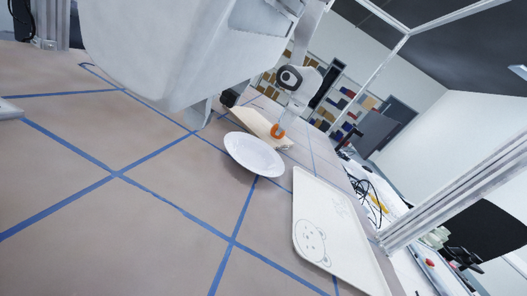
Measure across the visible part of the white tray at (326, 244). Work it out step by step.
Real span: about 39.4 cm
Opposite edges: (296, 166), (348, 283)
Apparent span = sqrt((348 - 296)^2 + (283 - 166)^2) = 128 px
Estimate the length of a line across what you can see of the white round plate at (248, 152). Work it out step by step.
Real span: about 21.4 cm
Opposite edges: (225, 135), (282, 173)
Apparent span = sqrt((282 - 225)^2 + (173 - 135)^2) = 69 px
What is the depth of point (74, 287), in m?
0.19
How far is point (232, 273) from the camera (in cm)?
28.1
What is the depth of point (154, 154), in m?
0.39
